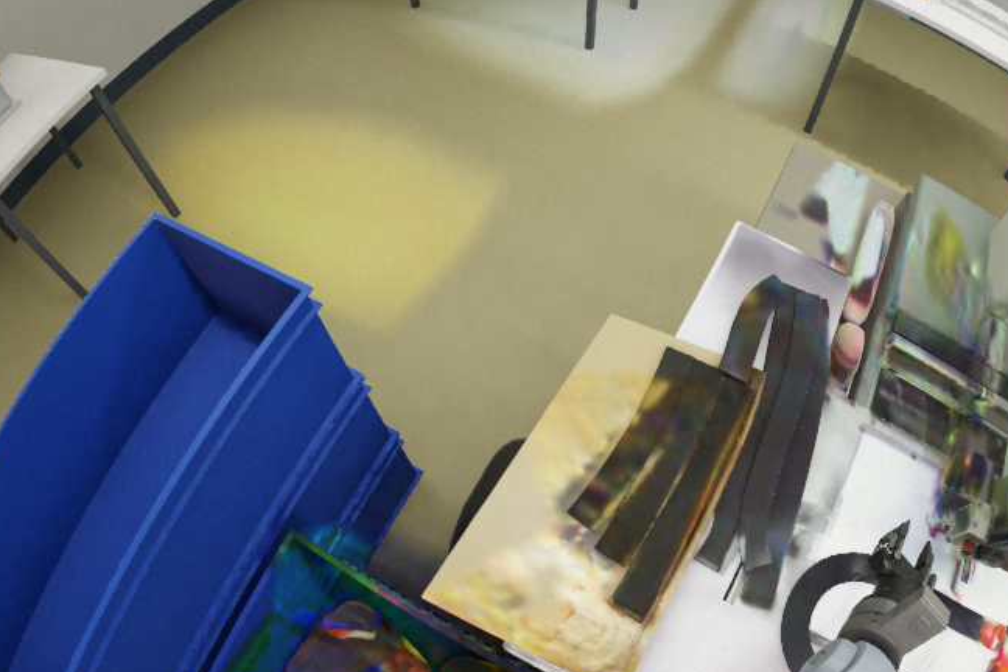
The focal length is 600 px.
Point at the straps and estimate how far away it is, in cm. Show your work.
Position in the image: (651, 461)
Edge pixels: (620, 438), (678, 472)
Size in the image = sqrt((678 - 620)^2 + (472 - 438)^2) = 67 px
Physical size ≈ 11.0 cm
Depth = focal length * physical size / size in the image = 600 * 11.0 / 67 = 98.5 cm
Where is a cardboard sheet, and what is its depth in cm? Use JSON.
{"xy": [493, 584], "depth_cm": 89.6}
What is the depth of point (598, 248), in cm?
223.6
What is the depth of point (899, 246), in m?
1.184
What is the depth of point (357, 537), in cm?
160.9
